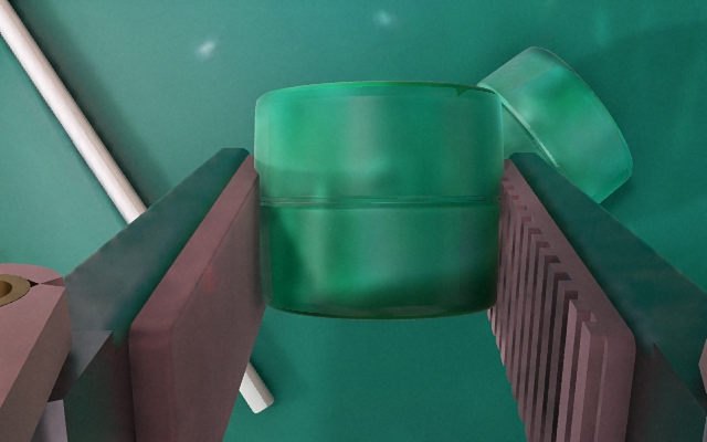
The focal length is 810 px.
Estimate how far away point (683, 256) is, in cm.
17.2
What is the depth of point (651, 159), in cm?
17.1
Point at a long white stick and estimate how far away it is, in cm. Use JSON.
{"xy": [55, 85], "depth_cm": 16.8}
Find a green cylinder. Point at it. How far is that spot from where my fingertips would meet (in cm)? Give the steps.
Where the fingertips would meet: pixel (377, 225), depth ≈ 11.2 cm
Green cylinder: pixel (330, 168), depth ≈ 9.1 cm
Forward = object depth − fingertip depth = 9.1 − 11.2 = -2.1 cm
Right of the fingertips ≈ -0.6 cm
Down from the fingertips ≈ -0.7 cm
Total distance = √(forward² + right² + down²) = √((-2.1)² + (-0.6)² + (-0.7)²) = 2.3 cm
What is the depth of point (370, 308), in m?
0.09
